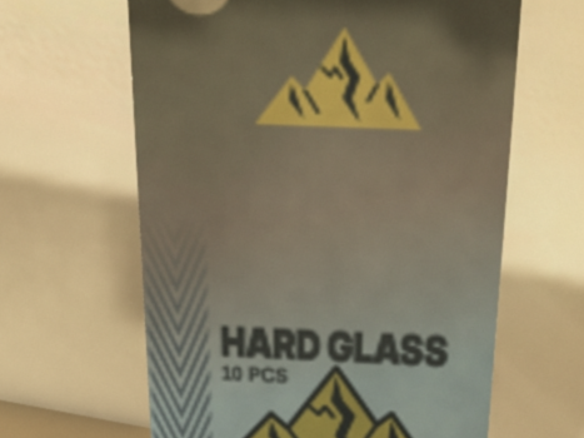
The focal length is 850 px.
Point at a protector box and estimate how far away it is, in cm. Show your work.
Location: (304, 332)
Edge pixels: (135, 139), (510, 146)
Size in pixels = sqrt((510 - 135)**2 + (146 - 139)**2) = 375 px
Actual size ~ 9.2 cm
Depth = focal length * actual size / size in pixels = 850 * 9.2 / 375 = 20.9 cm
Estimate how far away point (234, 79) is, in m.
0.205
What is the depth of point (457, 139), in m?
0.206
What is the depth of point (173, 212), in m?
0.215
